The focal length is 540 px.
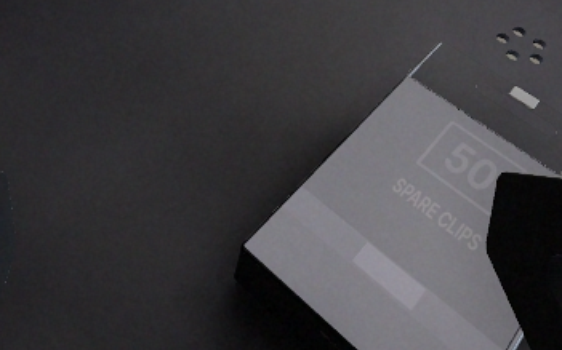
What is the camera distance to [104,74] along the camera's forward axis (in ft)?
0.529

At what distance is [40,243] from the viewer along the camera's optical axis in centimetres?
13.4

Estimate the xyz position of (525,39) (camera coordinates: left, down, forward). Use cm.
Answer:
(-8.4, -4.8, 19.4)

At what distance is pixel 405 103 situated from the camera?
0.471ft

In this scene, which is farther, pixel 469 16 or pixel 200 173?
pixel 469 16

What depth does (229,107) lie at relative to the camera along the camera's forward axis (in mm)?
162

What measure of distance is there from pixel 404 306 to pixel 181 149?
0.072 metres

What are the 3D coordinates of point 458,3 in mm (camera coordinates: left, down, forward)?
(-64, -63, 198)

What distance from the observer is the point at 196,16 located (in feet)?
0.584

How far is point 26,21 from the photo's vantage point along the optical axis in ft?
0.546

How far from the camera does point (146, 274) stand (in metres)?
0.135

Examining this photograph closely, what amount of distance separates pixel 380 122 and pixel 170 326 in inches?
2.82

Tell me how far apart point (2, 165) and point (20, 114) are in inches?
0.68

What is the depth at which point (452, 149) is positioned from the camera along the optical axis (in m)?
0.139

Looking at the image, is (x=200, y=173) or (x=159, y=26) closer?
(x=200, y=173)

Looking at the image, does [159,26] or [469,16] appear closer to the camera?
[159,26]

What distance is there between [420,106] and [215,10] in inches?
3.12
